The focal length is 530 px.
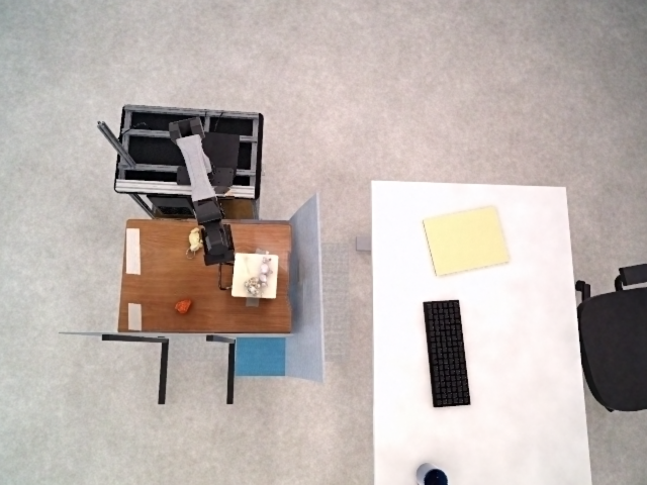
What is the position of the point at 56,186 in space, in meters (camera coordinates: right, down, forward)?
(-1.291, -0.271, 2.548)

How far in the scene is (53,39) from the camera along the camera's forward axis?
2.69 metres

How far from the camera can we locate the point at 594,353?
2.14m

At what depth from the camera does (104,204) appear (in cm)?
255.3

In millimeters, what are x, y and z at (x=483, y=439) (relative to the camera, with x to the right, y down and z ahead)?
(546, 670, 1797)

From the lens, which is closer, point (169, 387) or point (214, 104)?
point (169, 387)

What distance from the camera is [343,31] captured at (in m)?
2.85

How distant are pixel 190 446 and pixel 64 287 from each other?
939mm

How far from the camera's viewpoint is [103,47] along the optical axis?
2.71 m

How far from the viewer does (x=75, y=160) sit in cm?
258.2

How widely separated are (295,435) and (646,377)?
4.941 ft

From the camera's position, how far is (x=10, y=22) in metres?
2.69

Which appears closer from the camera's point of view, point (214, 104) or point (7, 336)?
point (7, 336)

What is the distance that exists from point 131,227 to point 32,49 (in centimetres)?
144.9

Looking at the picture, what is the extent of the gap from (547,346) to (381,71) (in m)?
1.67

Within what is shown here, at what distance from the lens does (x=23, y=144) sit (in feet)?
8.44
